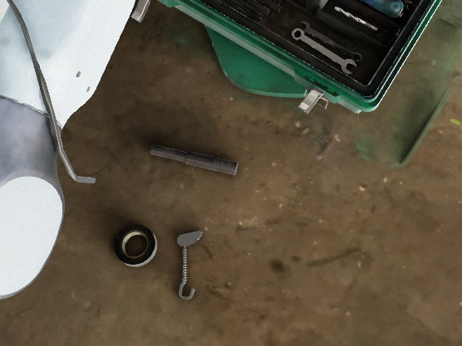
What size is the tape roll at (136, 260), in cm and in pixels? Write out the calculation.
Real span ≈ 5.7 cm
Edges: (120, 260), (150, 230)
Span in the image = √((150 - 120)² + (260 - 230)²) = 42 px
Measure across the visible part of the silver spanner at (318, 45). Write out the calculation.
Real span ≈ 9.5 cm
Edges: (293, 29), (346, 64)
Span in the image = √((346 - 293)² + (64 - 29)²) = 64 px
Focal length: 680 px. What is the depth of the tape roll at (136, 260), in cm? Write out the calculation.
Depth = focal length × real span / span in the image = 680 × 5.7 / 42 = 92.3 cm
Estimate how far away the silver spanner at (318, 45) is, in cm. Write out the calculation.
Depth = focal length × real span / span in the image = 680 × 9.5 / 64 = 100.9 cm
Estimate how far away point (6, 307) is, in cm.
94.3
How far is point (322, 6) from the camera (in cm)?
101.3
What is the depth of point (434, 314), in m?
0.97
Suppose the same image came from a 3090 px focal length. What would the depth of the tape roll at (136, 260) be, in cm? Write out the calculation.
Depth = focal length × real span / span in the image = 3090 × 5.7 / 42 = 419.4 cm
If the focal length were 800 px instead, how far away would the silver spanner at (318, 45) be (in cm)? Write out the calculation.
Depth = focal length × real span / span in the image = 800 × 9.5 / 64 = 118.8 cm
